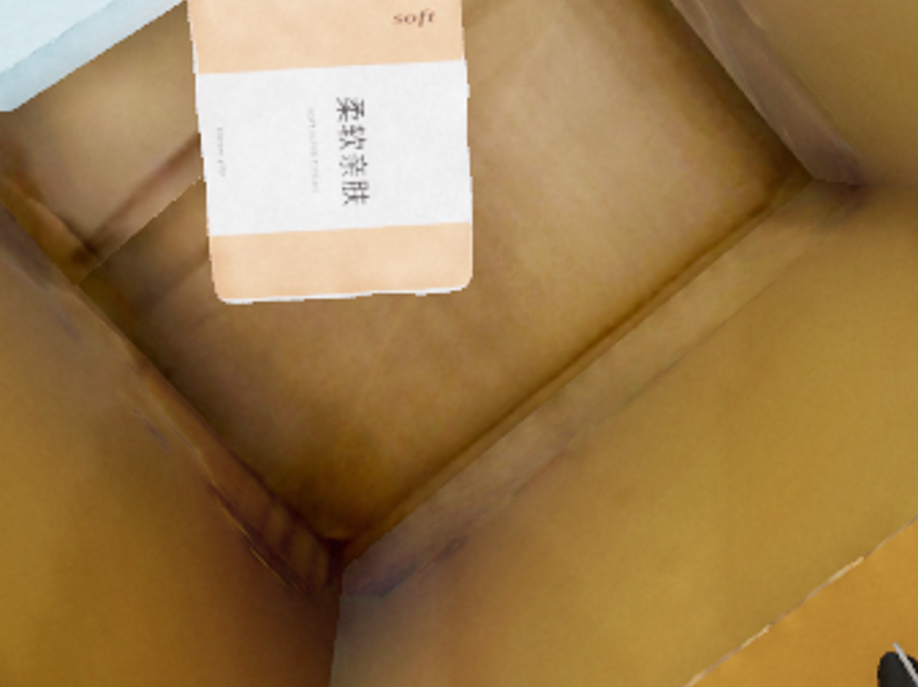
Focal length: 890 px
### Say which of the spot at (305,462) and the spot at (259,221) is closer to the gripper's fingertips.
I'd say the spot at (259,221).

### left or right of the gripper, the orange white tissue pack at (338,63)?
Left, as far as I can tell.

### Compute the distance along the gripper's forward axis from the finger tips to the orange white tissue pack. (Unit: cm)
20.4cm ahead.

